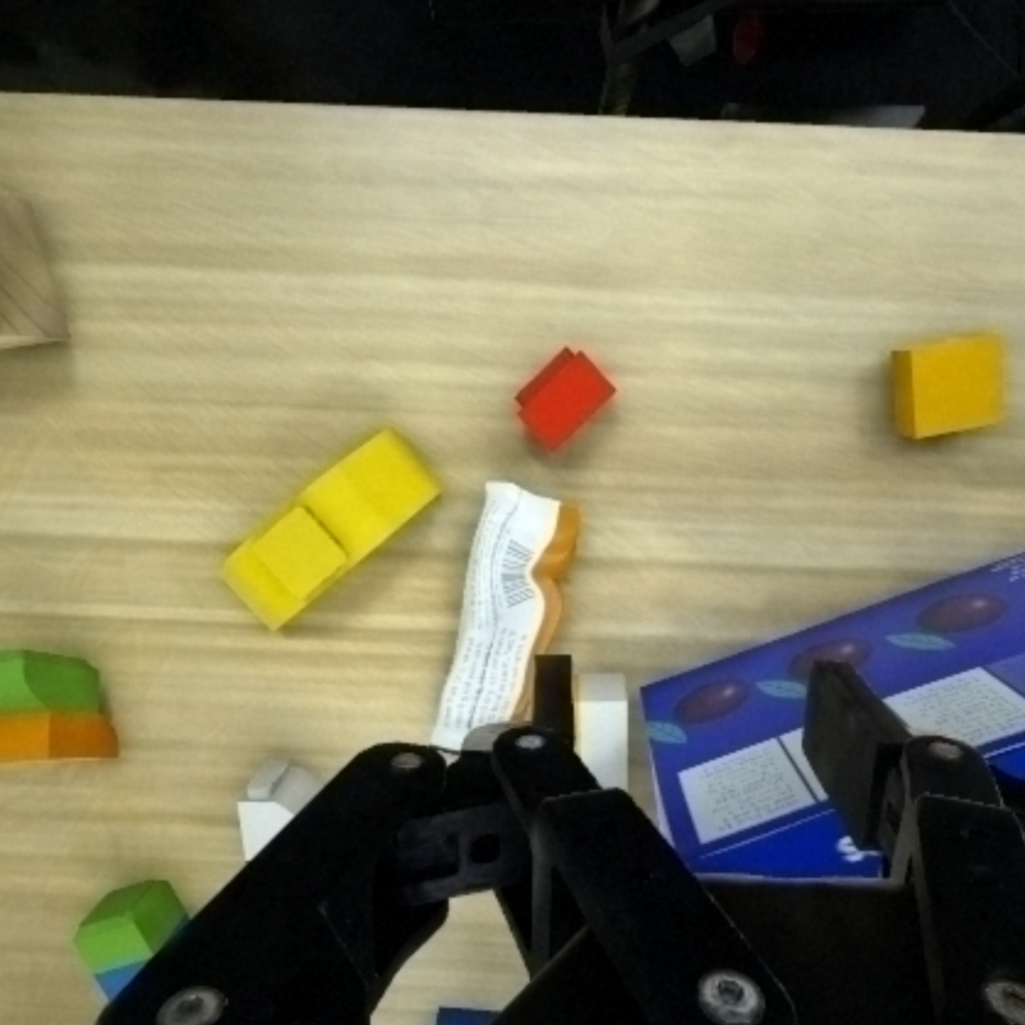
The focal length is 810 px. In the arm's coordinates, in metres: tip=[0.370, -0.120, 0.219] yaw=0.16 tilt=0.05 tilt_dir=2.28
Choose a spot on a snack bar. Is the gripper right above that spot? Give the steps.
Snack bar: at (528, 619)
Where the gripper would land: (632, 532)
Offset right in the image ~ -0.043 m
Offset up in the image ~ -0.036 m
Image right, in the arm's axes = (cos(yaw), sin(yaw)) = (cos(0.16), sin(0.16)) = (0.987, 0.159)
Image up, in the arm's axes = (-sin(yaw), cos(yaw)) = (-0.159, 0.987)
Move = offset right * image right + offset up * image up = -0.043 * (0.987, 0.159) + (-0.036) * (-0.159, 0.987) = (-0.037, -0.042) m
Goal = tip + move = (0.370, -0.120) + (-0.037, -0.042) = (0.333, -0.162) m
Length of the move = sqrt((-0.037)**2 + (-0.042)**2) = 0.056 m
Lined up (within 0.02 m)? 0.056 >= 0.02, so no
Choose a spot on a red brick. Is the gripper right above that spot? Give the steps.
Red brick: at (579, 381)
Where the gripper would land: (632, 532)
Offset right in the image ~ -0.025 m
Offset up in the image ~ 0.060 m
Image right, in the arm's axes = (cos(yaw), sin(yaw)) = (cos(0.16), sin(0.16)) = (0.987, 0.159)
Image up, in the arm's axes = (-sin(yaw), cos(yaw)) = (-0.159, 0.987)
Move = offset right * image right + offset up * image up = -0.025 * (0.987, 0.159) + 0.060 * (-0.159, 0.987) = (-0.034, 0.055) m
Goal = tip + move = (0.370, -0.120) + (-0.034, 0.055) = (0.336, -0.065) m
Length of the move = sqrt((-0.034)**2 + 0.055**2) = 0.065 m
Lined up (within 0.02 m)? 0.065 >= 0.02, so no
